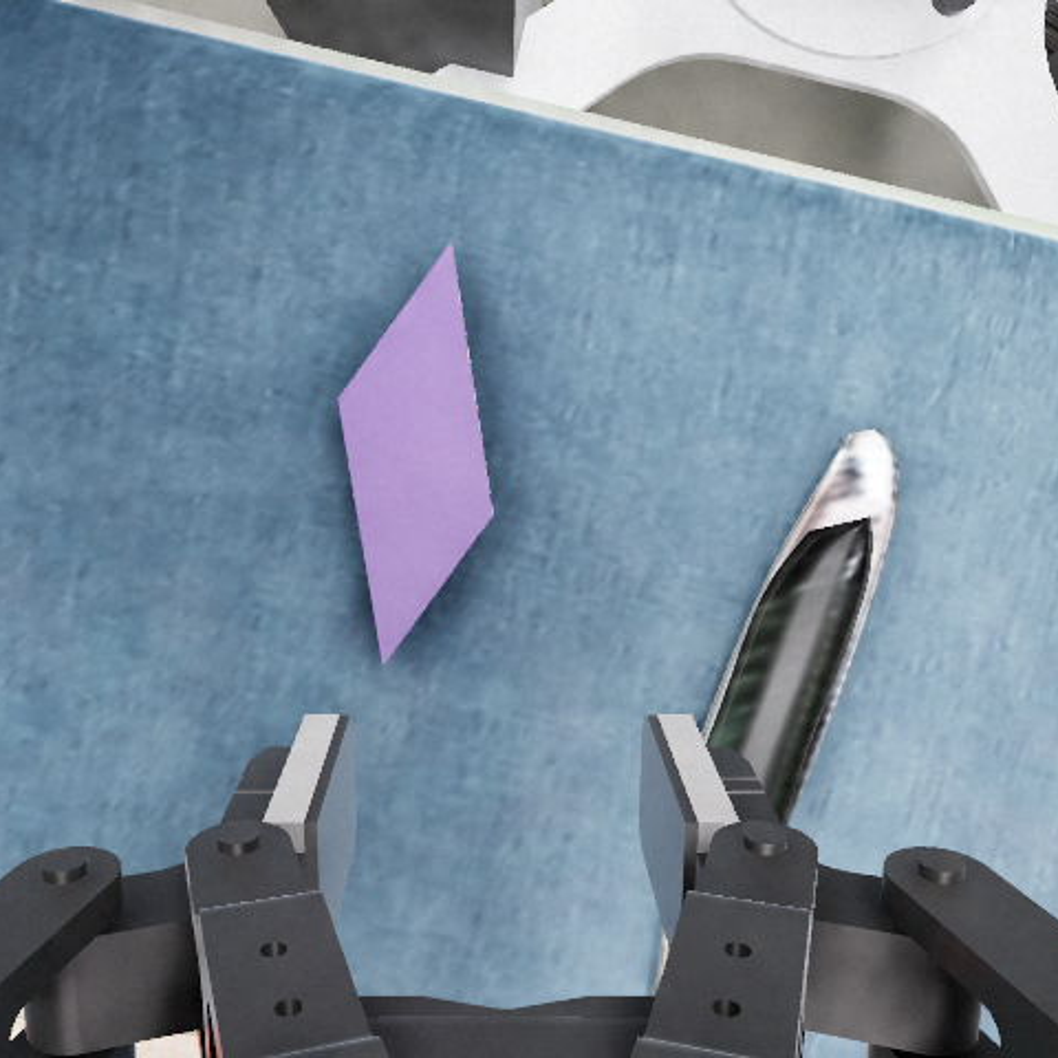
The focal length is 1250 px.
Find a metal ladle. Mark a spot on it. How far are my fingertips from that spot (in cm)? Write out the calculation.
Where the fingertips would meet: pixel (497, 787), depth ≈ 18.5 cm
Metal ladle: pixel (794, 629), depth ≈ 22.9 cm
Forward = object depth - fingertip depth = 22.9 - 18.5 = 4.4 cm
Right of the fingertips ≈ 5.5 cm
Down from the fingertips ≈ -2.0 cm
Distance = √(forward² + right² + down²) = √(4.4² + 5.5² + (-2.0)²) = 7.3 cm
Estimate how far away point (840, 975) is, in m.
0.138
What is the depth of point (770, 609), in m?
0.230
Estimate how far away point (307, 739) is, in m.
0.175
